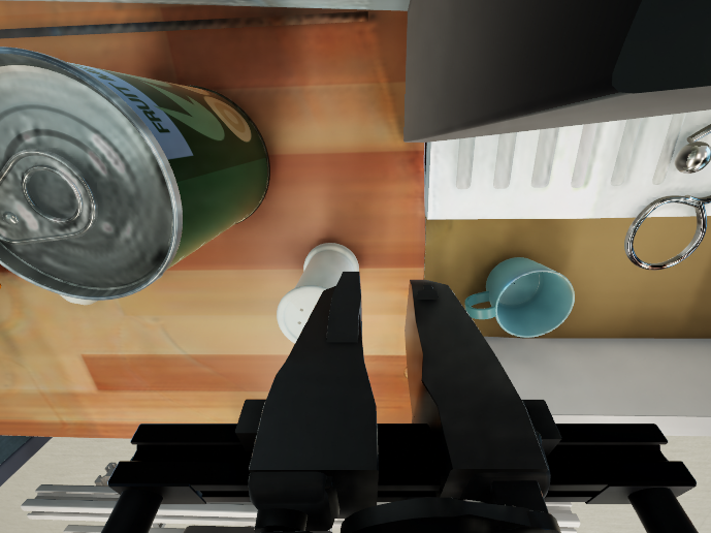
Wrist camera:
range to the point at 270,233: 17.0 centimetres
the green can at pixel 187,146 depth value: 9.4 centimetres
distance the teal cup at pixel 530,302 to the green can at pixel 187,146: 28.2 centimetres
the point at 157,225 ↔ the point at 96,43 distance: 11.3 centimetres
distant one of the point at 686,457, the teal cup at pixel 530,302: the point at 686,457
farther target (the point at 229,150, the point at 84,327): the point at 84,327
the point at 96,43 depth (from camera): 14.1 centimetres
the point at 209,283 distance to camera: 18.6 centimetres
